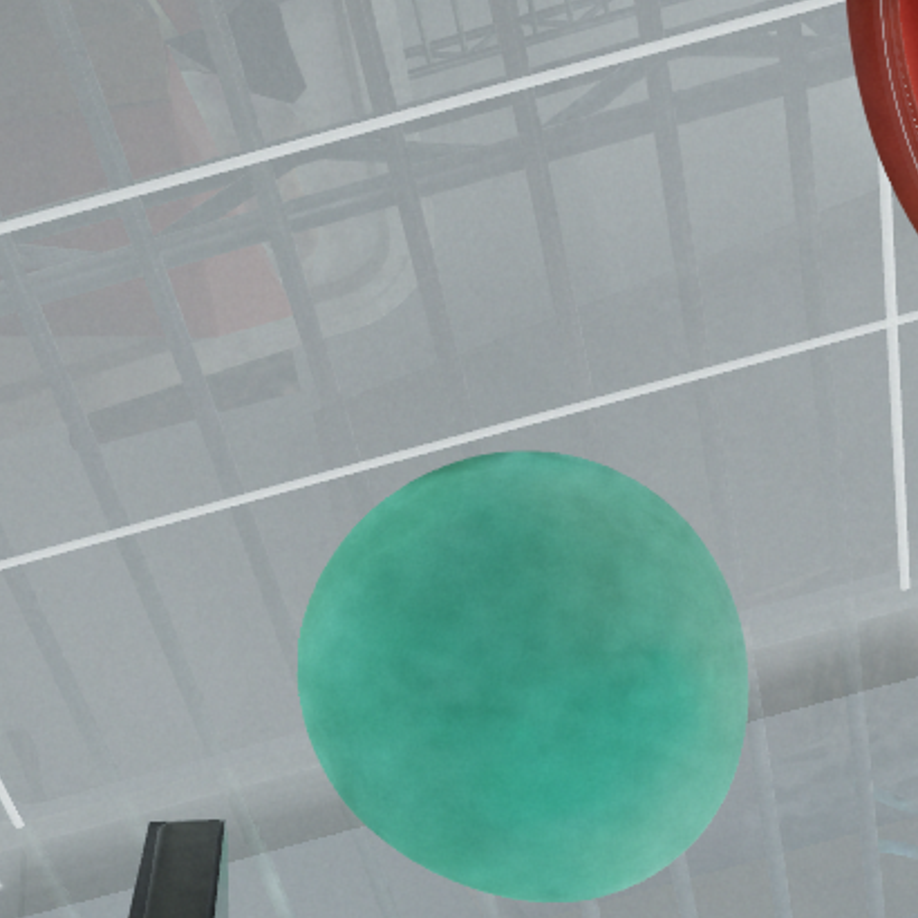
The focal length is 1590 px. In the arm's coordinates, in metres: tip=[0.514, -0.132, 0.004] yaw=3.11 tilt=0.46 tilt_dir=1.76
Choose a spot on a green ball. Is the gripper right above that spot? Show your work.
Green ball: at (592, 663)
Where the gripper would land: (440, 342)
Offset right in the picture ≈ 0.012 m
Offset up in the picture ≈ -0.020 m
Picture right, in the arm's axes = (cos(yaw), sin(yaw)) = (cos(3.11), sin(3.11)) = (-1.000, 0.032)
Picture up, in the arm's axes = (-sin(yaw), cos(yaw)) = (-0.032, -1.000)
Move = offset right × picture right + offset up × picture up = 0.012 × (-1.000, 0.032) + (-0.020) × (-0.032, -1.000) = (-0.011, 0.020) m
Goal = tip + move = (0.514, -0.132) + (-0.011, 0.020) = (0.503, -0.112) m
Distance to move = √((-0.011)² + 0.020²) = 0.023 m
Lined up (within 0.02 m)? 0.023 ≥ 0.02, so no
